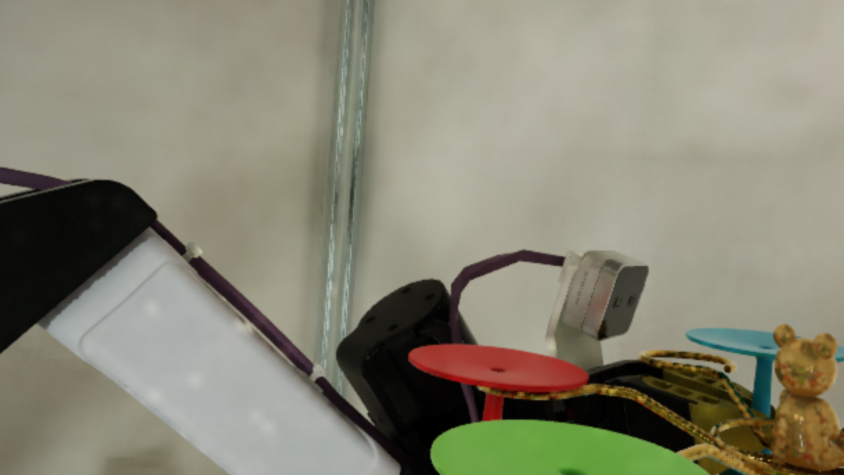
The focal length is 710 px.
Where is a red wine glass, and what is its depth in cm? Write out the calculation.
Position in the image: (552, 374)
Edge pixels: (408, 356), (589, 379)
Size in the image = √((589 - 408)² + (379 - 356)²) = 182 px
Physical size ≈ 7.4 cm
Depth = focal length · physical size / size in the image = 710 · 7.4 / 182 = 28.9 cm
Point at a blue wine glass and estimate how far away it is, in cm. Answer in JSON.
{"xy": [746, 345], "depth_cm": 34.2}
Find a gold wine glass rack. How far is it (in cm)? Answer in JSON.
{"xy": [799, 467], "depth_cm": 26.3}
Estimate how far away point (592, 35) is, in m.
0.772
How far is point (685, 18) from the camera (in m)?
0.716
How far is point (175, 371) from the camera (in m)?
0.308
